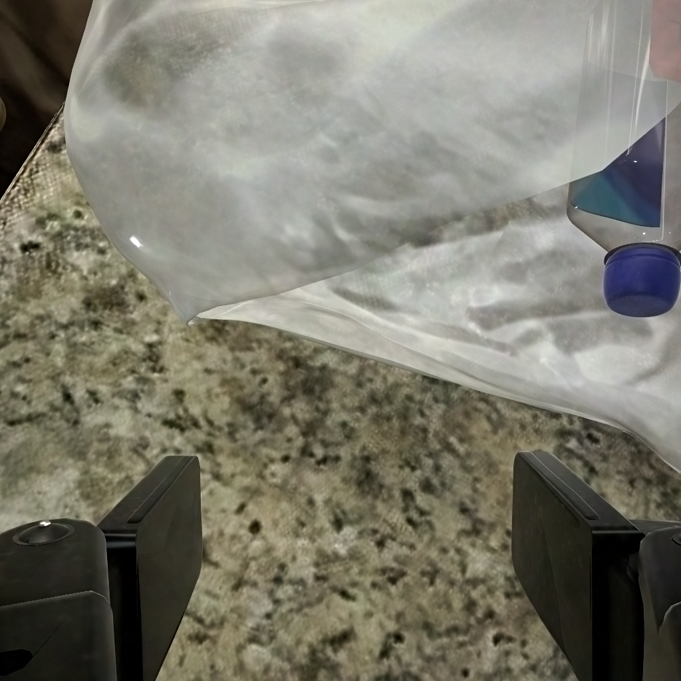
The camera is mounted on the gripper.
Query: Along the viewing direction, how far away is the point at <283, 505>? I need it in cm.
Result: 27.1 cm
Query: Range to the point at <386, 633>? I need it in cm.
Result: 26.4 cm
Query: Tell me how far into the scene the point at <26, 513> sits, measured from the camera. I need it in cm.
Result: 25.5 cm
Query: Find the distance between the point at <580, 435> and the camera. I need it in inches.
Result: 11.8 in
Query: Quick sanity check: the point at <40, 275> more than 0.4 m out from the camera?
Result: no
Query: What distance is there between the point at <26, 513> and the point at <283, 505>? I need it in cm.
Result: 10.7 cm
